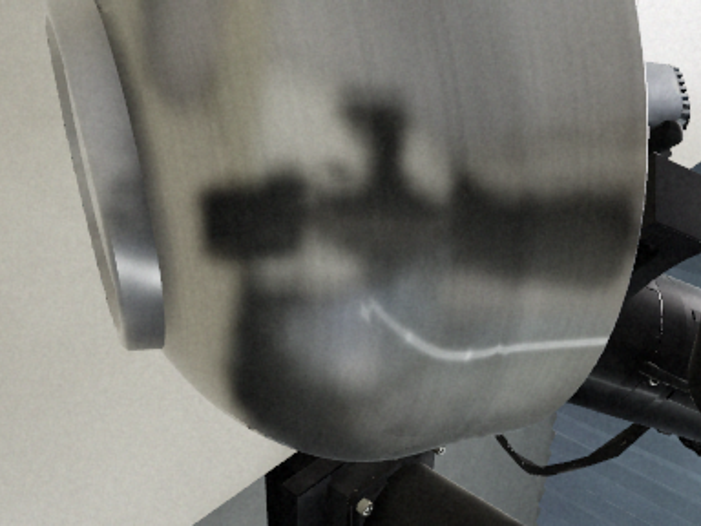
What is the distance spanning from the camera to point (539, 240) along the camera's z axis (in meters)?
0.091

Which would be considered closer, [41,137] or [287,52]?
[287,52]

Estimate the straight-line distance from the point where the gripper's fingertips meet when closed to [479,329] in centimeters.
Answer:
2.0

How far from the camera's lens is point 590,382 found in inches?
8.74

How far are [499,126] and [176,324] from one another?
60mm

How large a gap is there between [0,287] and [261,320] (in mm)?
188

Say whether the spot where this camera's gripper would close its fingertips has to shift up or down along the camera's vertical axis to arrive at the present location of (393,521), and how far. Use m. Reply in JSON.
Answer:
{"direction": "down", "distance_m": 0.138}

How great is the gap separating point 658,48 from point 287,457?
53.9 centimetres

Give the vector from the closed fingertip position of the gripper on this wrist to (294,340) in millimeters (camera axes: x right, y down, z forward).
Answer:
(-6, 3, 5)

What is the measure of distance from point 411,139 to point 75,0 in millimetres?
62

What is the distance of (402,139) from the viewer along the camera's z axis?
82 mm

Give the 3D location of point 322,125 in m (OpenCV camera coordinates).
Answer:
(-0.003, -0.017, 0.083)

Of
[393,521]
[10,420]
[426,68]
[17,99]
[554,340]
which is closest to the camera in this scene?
[426,68]

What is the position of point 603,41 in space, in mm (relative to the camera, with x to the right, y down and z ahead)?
(33, -29, 87)

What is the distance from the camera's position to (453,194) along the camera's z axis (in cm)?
8.5

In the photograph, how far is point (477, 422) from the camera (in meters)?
0.115

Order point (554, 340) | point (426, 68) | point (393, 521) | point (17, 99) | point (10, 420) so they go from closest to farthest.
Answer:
point (426, 68) < point (554, 340) < point (17, 99) < point (10, 420) < point (393, 521)

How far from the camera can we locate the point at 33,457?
280 millimetres

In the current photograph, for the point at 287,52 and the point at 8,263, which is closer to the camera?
the point at 287,52

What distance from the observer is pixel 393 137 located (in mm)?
82

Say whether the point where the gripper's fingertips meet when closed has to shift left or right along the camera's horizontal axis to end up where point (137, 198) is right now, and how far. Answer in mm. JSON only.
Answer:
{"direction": "left", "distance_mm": 30}

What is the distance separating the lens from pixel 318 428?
0.111m

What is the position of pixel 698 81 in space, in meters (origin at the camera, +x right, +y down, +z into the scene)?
(0.413, -0.216, 0.800)

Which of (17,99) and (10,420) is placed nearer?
(17,99)

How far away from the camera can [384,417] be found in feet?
0.343

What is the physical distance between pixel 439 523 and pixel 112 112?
331 mm
